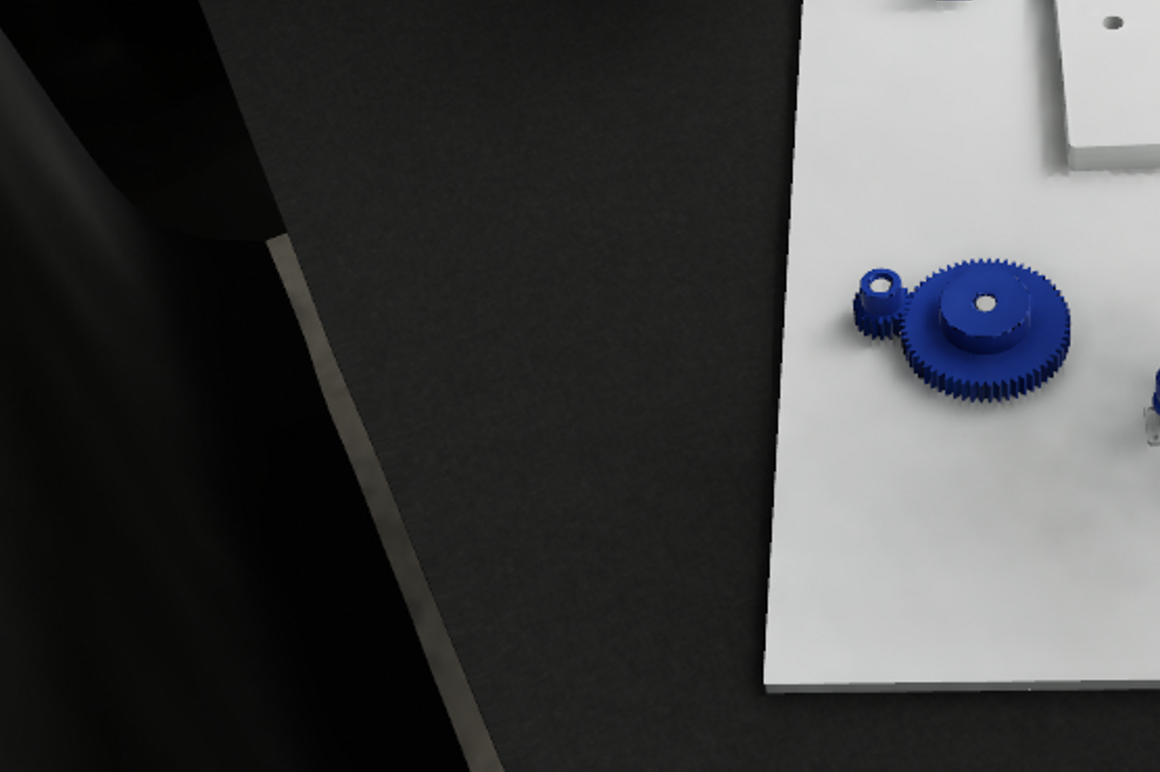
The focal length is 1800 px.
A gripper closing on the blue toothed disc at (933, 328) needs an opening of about 6 centimeters.
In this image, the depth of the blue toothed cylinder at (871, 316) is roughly 67 centimeters.
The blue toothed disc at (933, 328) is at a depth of 67 centimeters.
